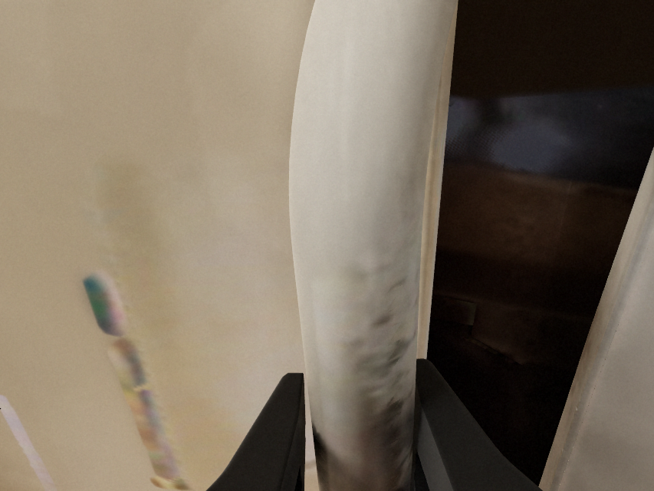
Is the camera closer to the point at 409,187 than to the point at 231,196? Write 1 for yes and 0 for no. 1
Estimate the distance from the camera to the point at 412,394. around 0.109 metres
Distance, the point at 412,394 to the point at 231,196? around 0.055 metres
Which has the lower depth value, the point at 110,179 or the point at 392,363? the point at 392,363
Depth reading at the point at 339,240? around 0.083 metres
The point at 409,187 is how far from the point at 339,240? around 0.009 metres
